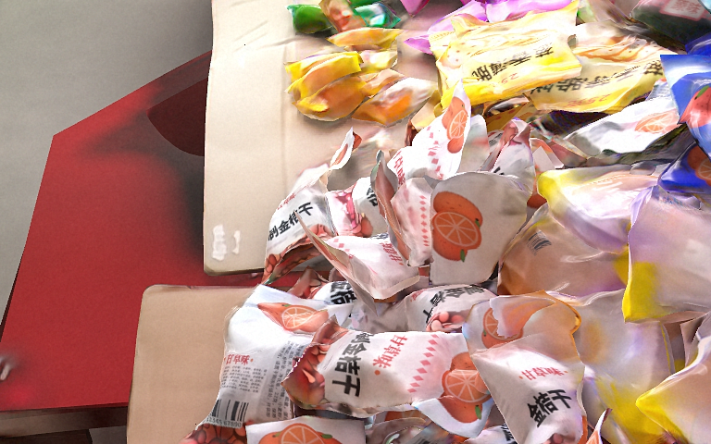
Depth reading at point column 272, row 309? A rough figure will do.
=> 1.3 meters.
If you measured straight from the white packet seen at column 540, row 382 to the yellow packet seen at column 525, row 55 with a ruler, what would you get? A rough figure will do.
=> 0.4 meters.
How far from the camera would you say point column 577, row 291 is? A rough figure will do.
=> 1.3 meters.
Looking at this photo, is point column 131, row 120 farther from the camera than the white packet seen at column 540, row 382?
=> Yes.
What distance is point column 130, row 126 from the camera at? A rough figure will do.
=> 2.2 meters.
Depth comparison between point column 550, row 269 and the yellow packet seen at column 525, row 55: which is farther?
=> The yellow packet seen at column 525, row 55.
